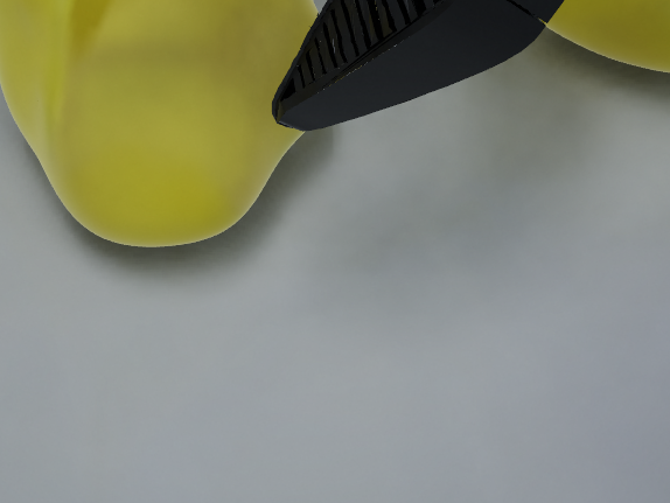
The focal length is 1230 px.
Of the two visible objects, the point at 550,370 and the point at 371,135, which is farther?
the point at 371,135

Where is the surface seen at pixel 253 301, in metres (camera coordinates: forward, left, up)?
(0.309, 0.020, -0.013)

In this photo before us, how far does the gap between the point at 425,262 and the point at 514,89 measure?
5.9 centimetres

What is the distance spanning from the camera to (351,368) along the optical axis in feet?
1.000

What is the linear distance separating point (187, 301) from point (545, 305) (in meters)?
0.091

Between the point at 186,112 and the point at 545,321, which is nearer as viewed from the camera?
the point at 186,112

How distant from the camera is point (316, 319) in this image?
309 millimetres

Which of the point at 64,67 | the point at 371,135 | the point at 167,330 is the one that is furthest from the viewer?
the point at 371,135

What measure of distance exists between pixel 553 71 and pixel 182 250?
116mm

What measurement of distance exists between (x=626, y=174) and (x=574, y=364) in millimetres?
57

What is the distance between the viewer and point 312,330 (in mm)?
308

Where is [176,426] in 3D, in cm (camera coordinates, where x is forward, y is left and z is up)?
(29.5, 3.8, -4.2)

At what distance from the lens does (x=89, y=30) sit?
24.9 centimetres

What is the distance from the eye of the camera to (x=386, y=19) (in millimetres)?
227

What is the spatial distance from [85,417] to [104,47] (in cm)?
9.3

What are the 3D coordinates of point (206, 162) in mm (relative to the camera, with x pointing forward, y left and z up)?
(272, 29, 20)

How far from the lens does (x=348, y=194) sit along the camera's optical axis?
323 mm

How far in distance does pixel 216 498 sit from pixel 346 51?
11.5 cm

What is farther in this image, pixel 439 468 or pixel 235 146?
pixel 439 468

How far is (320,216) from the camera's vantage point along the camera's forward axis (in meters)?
0.320

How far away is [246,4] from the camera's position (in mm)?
257

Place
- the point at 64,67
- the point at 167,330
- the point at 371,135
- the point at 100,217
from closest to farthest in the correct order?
the point at 64,67 → the point at 100,217 → the point at 167,330 → the point at 371,135

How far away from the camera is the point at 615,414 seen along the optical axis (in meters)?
0.307
